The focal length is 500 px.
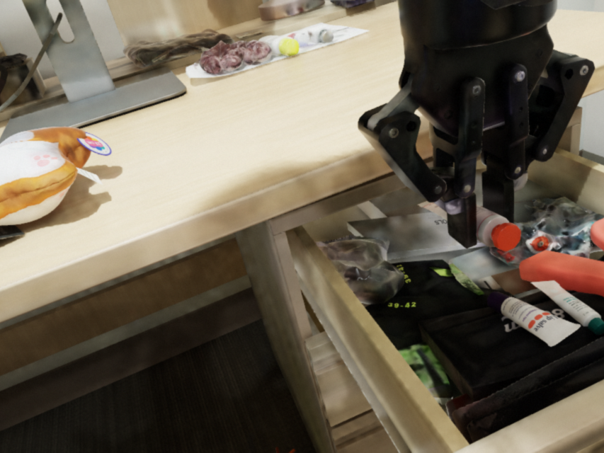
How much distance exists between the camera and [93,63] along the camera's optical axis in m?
0.736

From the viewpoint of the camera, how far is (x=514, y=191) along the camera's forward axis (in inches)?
11.93

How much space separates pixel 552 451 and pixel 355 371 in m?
0.228

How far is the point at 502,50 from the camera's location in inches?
10.01

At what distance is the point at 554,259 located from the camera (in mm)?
478

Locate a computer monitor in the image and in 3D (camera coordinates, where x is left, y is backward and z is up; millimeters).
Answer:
[80,109], at (309, -699, 163)

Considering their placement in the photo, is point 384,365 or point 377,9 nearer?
point 384,365

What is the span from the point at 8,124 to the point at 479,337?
26.85 inches

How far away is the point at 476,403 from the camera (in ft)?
1.128

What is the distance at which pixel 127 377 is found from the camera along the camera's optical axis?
1.346 m

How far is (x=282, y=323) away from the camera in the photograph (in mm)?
755

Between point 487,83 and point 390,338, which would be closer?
point 487,83

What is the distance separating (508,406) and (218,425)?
0.939 metres

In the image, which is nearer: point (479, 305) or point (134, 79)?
point (479, 305)

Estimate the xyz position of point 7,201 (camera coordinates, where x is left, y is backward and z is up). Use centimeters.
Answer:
(22.2, -37.7, 1.9)

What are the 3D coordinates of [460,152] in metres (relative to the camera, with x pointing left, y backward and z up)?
(-0.085, -0.269, 0.040)

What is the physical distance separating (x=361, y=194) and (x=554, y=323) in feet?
0.721

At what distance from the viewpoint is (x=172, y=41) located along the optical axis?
87.4 centimetres
